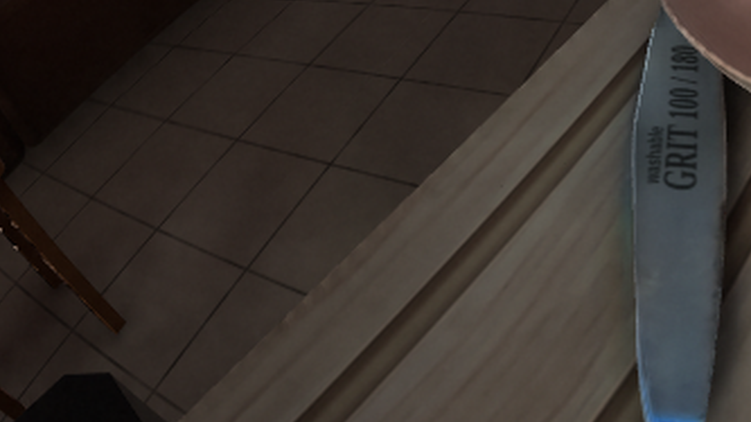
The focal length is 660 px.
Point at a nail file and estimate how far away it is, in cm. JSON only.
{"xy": [666, 310], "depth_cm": 13.4}
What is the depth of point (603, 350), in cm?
14.3
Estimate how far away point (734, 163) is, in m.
0.18
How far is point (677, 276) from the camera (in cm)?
14.0
